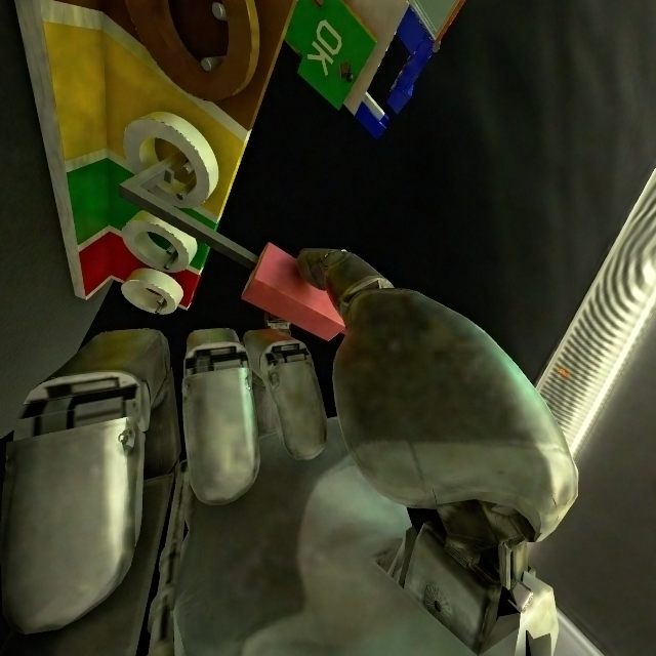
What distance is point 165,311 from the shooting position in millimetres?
204

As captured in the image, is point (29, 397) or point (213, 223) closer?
point (29, 397)

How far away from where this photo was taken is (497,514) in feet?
0.130

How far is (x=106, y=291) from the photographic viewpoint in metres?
0.232

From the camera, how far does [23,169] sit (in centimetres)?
10.7

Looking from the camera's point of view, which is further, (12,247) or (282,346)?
(12,247)

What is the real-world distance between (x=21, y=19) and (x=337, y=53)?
25.1 cm

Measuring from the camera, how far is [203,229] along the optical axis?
106mm

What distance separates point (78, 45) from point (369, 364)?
0.177m

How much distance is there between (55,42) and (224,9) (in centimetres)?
7.0

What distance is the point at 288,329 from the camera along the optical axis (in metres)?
0.145

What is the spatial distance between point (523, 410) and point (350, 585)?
1.69 inches

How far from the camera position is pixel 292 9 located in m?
0.097

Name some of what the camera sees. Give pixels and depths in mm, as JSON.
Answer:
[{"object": "orange-brown ring", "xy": [246, 52], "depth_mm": 87}, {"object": "tag", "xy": [318, 42], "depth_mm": 221}, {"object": "light ring", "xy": [156, 278], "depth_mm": 183}]

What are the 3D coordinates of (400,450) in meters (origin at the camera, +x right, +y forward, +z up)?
(0.013, 0.040, -0.022)

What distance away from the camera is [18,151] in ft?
0.333

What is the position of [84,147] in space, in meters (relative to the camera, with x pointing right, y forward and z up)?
(-0.130, 0.120, 0.097)
